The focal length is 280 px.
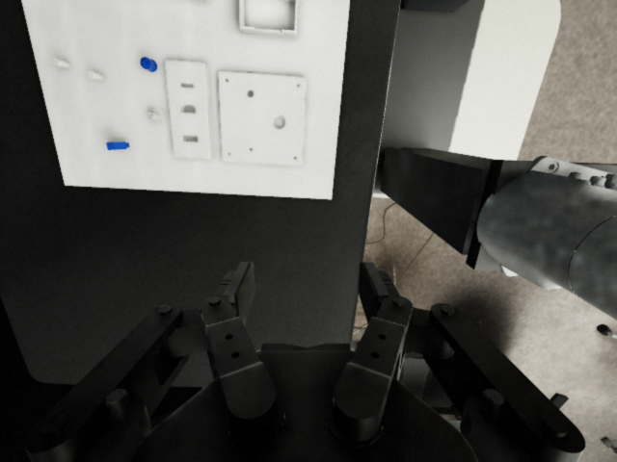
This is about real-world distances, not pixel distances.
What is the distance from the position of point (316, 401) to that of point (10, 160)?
547 millimetres

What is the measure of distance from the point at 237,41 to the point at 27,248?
1.468 feet

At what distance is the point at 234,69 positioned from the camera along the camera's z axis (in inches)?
14.28

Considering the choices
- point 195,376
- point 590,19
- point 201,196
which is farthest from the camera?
point 590,19

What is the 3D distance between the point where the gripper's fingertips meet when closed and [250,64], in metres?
0.317

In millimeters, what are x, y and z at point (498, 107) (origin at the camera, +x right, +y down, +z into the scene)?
(583, -379, 871)

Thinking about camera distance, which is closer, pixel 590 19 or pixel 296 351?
pixel 296 351

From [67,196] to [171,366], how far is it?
17.30 inches

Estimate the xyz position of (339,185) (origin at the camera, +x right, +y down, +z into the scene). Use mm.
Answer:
(47, -68, 424)

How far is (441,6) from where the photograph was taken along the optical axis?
2.444ft

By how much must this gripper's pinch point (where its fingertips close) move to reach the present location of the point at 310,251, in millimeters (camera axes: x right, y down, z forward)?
(5, 6, 294)

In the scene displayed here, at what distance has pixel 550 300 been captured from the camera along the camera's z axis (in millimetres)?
1477

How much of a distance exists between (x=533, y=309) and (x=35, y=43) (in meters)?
2.004

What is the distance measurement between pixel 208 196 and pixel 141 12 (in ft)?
0.760

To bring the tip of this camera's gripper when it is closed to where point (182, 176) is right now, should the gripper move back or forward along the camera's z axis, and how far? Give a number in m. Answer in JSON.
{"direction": "forward", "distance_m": 0.241}

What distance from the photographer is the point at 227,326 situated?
100mm

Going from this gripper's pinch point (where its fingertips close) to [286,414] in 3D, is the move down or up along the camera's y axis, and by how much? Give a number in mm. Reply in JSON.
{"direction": "down", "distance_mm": 22}

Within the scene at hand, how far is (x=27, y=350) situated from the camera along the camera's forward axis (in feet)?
1.676

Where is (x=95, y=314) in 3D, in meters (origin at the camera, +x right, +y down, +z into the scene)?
(-0.365, 0.143, 0.489)

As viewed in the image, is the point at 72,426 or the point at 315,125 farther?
the point at 315,125

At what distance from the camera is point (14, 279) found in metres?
0.462

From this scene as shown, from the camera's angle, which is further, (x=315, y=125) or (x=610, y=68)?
(x=610, y=68)

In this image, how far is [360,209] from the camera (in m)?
0.438

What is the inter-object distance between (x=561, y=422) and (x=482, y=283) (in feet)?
5.233

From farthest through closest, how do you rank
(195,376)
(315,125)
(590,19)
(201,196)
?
(590,19)
(195,376)
(201,196)
(315,125)

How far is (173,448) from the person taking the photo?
0.222ft

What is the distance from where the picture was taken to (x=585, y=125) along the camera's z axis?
117.9 cm
